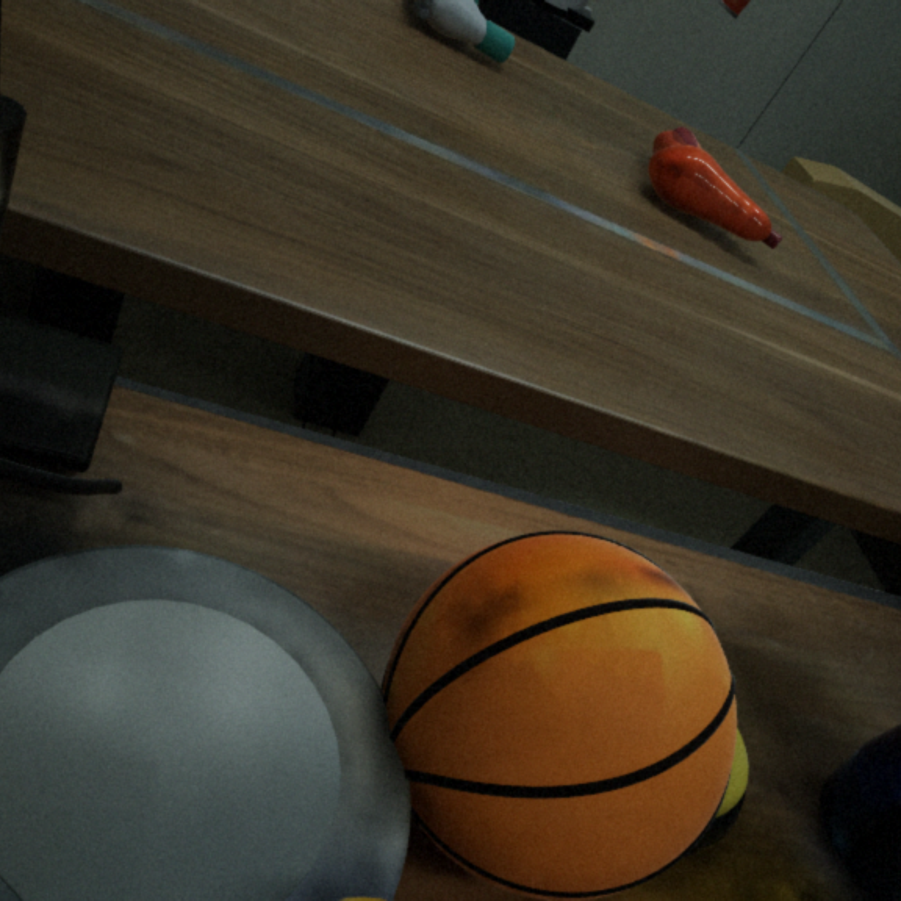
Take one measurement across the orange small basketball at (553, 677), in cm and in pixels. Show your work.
True span ≈ 11.0 cm
Edges: (517, 536), (610, 894)
Apparent span = √((610 − 517)² + (894 − 536)²) = 370 px
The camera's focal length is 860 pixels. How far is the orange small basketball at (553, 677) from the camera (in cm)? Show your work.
Distance = focal length × true span / apparent span = 860 × 11.0 / 370 = 25.6 cm
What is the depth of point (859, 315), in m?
0.860
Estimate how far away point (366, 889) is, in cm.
23.5
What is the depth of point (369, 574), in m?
0.385
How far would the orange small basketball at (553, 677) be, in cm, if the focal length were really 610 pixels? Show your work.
Distance = focal length × true span / apparent span = 610 × 11.0 / 370 = 18.1 cm
